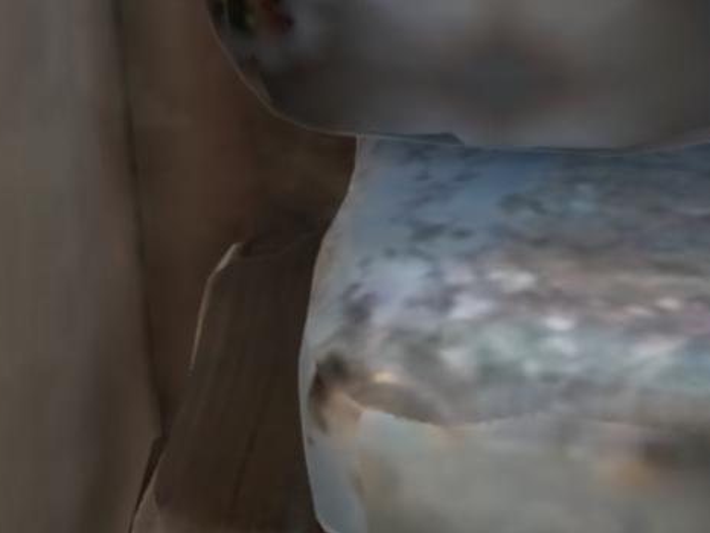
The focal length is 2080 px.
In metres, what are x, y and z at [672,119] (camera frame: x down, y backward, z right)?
(-0.029, -0.404, 0.062)

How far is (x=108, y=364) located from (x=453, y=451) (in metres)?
0.162

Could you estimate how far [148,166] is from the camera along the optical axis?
52.5 centimetres

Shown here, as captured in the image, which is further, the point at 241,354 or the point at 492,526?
the point at 241,354

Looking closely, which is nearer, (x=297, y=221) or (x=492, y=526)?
(x=492, y=526)

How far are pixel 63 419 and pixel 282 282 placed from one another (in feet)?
0.228

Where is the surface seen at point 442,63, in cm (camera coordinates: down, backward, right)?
(-3.9, -40.0, 1.7)

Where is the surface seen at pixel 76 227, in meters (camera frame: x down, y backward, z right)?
(-0.009, -0.465, -0.062)

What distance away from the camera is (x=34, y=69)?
0.424 metres

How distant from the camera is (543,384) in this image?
362mm

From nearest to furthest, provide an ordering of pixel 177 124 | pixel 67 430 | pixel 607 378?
pixel 607 378 < pixel 67 430 < pixel 177 124

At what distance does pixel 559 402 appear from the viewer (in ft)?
1.176

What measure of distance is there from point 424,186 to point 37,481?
10.0 cm

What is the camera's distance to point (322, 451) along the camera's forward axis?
0.375m

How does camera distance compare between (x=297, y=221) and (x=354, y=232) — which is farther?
(x=297, y=221)

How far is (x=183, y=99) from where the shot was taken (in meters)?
0.514

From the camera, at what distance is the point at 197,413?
455mm

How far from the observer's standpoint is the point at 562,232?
1.318ft

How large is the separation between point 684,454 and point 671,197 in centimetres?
7.8

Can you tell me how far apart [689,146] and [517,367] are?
90 mm

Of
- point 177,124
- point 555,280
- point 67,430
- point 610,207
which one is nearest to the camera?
point 555,280

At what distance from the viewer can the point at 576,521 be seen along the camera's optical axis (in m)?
0.362
